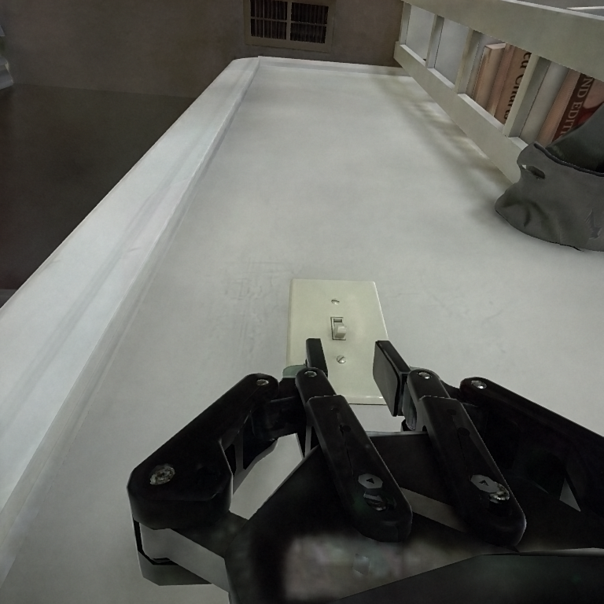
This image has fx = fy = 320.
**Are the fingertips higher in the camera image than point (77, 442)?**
yes

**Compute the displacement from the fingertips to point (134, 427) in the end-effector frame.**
12.3cm left, 4.7cm down, 1.4cm forward

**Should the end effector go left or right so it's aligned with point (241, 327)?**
left

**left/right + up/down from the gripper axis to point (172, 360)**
11.3cm left, 2.3cm down

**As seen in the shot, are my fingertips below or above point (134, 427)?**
above

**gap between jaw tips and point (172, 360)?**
12.8cm

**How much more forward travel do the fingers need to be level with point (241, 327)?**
8.5cm

